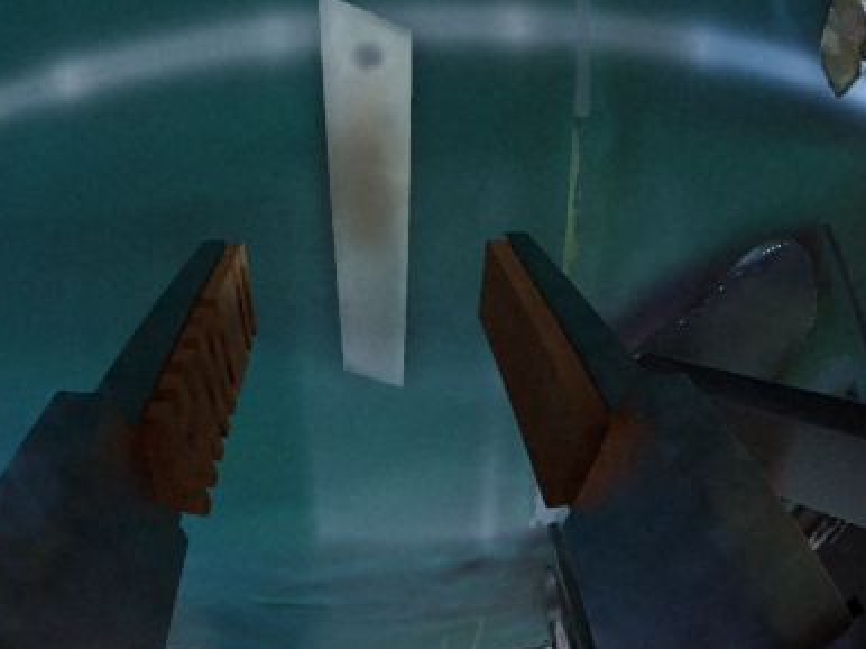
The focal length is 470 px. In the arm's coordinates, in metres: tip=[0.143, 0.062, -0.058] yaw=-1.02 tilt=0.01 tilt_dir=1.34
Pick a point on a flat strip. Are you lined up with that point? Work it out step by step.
Flat strip: at (375, 333)
Spot straight below the gripper: (364, 203)
Offset right in the picture ≈ 0.002 m
Offset up in the picture ≈ -0.035 m
Picture right, in the arm's axes = (cos(yaw), sin(yaw)) = (cos(-1.02), sin(-1.02)) = (0.523, -0.852)
Picture up, in the arm's axes = (-sin(yaw), cos(yaw)) = (0.852, 0.523)
Move = offset right × picture right + offset up × picture up = 0.002 × (0.523, -0.852) + (-0.035) × (0.852, 0.523) = (-0.029, -0.020) m
Target = tip + move = (0.143, 0.062) + (-0.029, -0.020) = (0.114, 0.042) m
Length of the move = √((-0.029)² + (-0.020)²) = 0.035 m
Lined up (within 0.02 m)? 0.035 ≥ 0.02, so no
